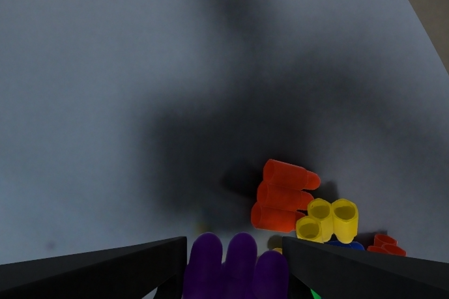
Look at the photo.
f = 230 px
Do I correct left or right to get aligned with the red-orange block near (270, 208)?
Right.
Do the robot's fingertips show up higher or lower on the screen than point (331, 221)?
Lower.
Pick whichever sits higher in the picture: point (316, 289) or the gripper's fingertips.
The gripper's fingertips.
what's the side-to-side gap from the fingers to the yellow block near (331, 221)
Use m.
Right: 0.058 m.
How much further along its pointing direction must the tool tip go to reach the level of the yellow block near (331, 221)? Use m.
0.052 m.
